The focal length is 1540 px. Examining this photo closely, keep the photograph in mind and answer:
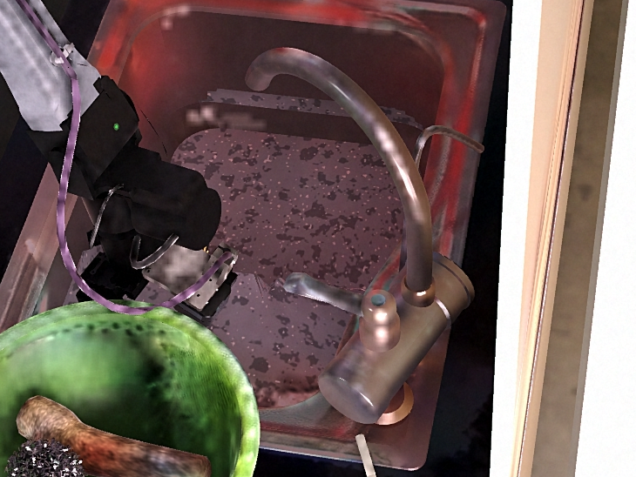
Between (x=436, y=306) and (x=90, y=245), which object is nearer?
(x=436, y=306)

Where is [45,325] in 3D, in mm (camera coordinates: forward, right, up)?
(1317, -233, -74)

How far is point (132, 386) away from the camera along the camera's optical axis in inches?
53.75

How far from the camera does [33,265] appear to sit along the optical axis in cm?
148.0

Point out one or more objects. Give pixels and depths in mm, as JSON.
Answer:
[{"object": "thin tap", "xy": [455, 135], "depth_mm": 1320}, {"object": "dark round scrubber", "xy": [34, 474], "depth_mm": 1280}, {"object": "silver tap lever", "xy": [315, 287], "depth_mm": 1250}, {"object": "gooseneck tap", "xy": [360, 376], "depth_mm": 1258}]

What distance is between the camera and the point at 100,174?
1323 millimetres

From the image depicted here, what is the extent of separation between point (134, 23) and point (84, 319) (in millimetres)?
466

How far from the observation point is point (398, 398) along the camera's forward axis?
1.33 meters

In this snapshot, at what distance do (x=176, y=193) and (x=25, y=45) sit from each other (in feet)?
0.59

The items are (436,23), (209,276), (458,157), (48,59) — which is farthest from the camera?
(436,23)

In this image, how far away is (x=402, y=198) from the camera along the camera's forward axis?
1.20m

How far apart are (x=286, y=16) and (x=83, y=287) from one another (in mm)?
497

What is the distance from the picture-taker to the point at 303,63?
120.0 centimetres

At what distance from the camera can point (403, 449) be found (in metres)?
1.33

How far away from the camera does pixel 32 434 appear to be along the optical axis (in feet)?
4.30

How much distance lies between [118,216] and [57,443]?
0.698ft

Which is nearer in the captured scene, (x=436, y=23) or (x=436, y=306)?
(x=436, y=306)

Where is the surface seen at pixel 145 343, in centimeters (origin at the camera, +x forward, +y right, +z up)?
(133.4, -14.9, -9.1)
